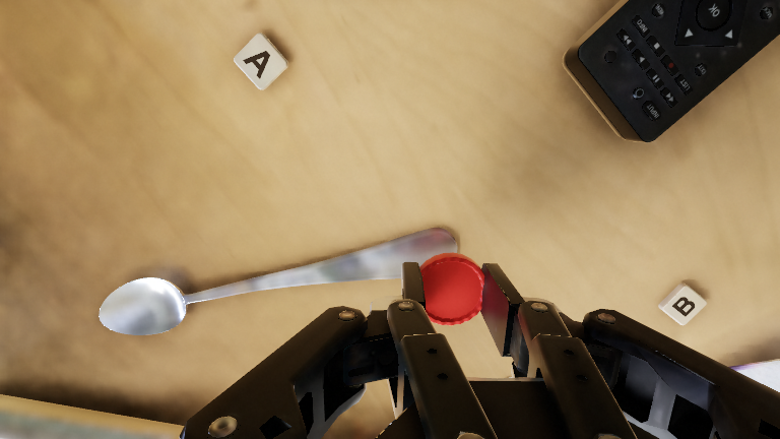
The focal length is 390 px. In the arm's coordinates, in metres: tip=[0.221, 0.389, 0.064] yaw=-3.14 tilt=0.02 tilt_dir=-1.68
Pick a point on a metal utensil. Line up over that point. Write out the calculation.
Metal utensil: at (127, 314)
Going straight down, the gripper lands at: (436, 251)
Gap right in the image ≈ -0.166 m
Gap up in the image ≈ -0.038 m
Image right, in the arm's axes = (cos(yaw), sin(yaw)) = (cos(-3.14), sin(-3.14)) = (-1.000, -0.002)
Image up, in the arm's axes = (-sin(yaw), cos(yaw)) = (0.002, -1.000)
Move = gap right × image right + gap up × image up = -0.166 × (-1.000, -0.002) + (-0.038) × (0.002, -1.000) = (0.166, 0.038) m
New position = tip + move = (0.221, 0.389) + (0.166, 0.038) = (0.387, 0.427) m
Distance to move = √(0.166² + 0.038²) = 0.170 m
Lined up before moving (within 0.02 m)? 0.170 ≥ 0.02, so no
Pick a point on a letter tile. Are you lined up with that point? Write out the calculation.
Letter tile: at (254, 55)
Going straight down, the gripper lands at: (436, 251)
Gap right in the image ≈ -0.090 m
Gap up in the image ≈ 0.094 m
Image right, in the arm's axes = (cos(yaw), sin(yaw)) = (cos(-3.14), sin(-3.14)) = (-1.000, -0.002)
Image up, in the arm's axes = (-sin(yaw), cos(yaw)) = (0.002, -1.000)
Move = gap right × image right + gap up × image up = -0.090 × (-1.000, -0.002) + 0.094 × (0.002, -1.000) = (0.090, -0.094) m
New position = tip + move = (0.221, 0.389) + (0.090, -0.094) = (0.311, 0.295) m
Distance to move = √(0.090² + (-0.094)²) = 0.130 m
Lined up (within 0.02 m)? 0.130 ≥ 0.02, so no
